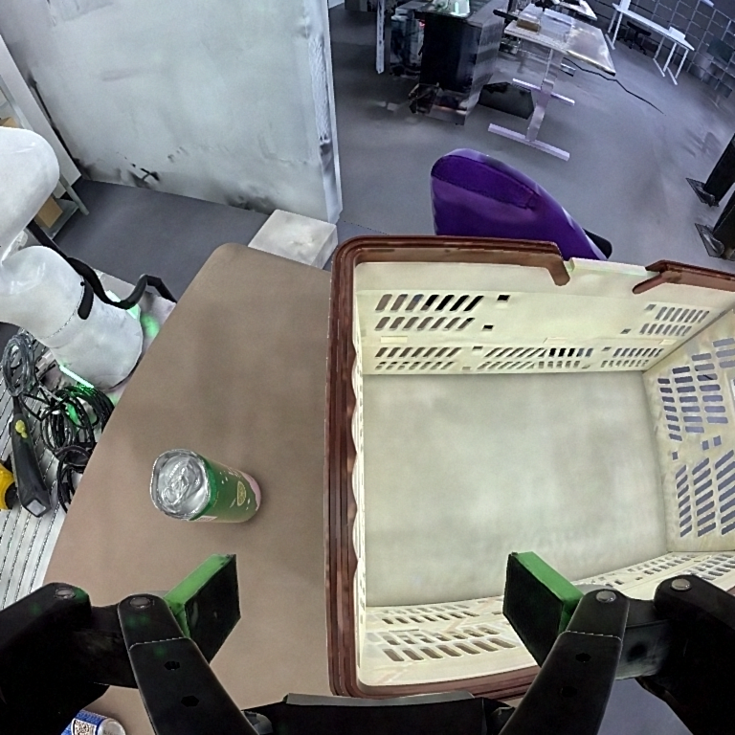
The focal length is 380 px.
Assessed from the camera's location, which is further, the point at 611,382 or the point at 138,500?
the point at 611,382

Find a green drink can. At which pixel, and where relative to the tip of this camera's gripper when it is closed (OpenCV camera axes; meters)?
(189, 476), offset (-0.127, 0.006, 0.125)

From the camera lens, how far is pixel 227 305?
0.444m

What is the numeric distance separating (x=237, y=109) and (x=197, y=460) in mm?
1393

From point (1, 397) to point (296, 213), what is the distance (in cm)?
137.4

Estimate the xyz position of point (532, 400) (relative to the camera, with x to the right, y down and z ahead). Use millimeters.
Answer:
(181, 36, 387)

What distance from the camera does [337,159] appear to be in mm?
1383

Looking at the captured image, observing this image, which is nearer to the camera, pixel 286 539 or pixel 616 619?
pixel 616 619

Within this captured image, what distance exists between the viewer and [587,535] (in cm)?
32.8

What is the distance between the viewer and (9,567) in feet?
1.293

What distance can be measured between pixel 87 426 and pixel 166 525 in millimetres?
243

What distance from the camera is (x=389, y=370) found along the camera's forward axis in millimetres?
382

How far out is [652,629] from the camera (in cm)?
5.0

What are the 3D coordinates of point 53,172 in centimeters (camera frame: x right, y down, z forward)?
(-35.4, -21.9, 28.0)

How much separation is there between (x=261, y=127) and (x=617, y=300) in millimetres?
1381

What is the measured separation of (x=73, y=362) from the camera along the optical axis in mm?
442

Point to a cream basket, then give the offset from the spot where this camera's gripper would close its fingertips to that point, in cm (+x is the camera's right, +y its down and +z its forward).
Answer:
(416, 462), offset (4.7, 2.3, 24.9)

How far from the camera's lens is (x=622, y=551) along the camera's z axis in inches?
12.48

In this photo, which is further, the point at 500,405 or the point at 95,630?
the point at 500,405
